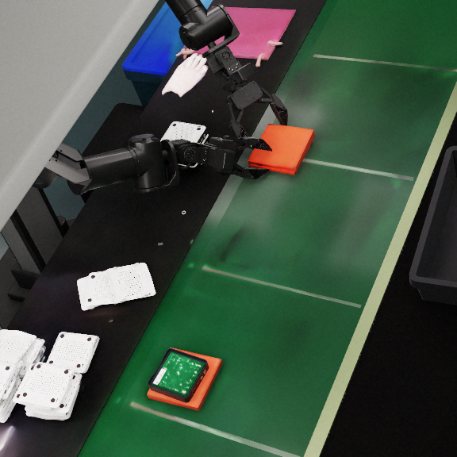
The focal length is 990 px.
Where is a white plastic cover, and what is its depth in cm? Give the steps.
Location: (138, 269)
Edges: (109, 286), (151, 277)
Size in the image = √((151 − 109)² + (286 − 277)²) = 43 px
True size ≈ 10.2 cm
Depth = focal length × true size / size in the image = 990 × 10.2 / 43 = 234.8 cm
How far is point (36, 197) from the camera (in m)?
2.850
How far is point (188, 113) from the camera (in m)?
2.731
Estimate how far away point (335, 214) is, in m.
2.357
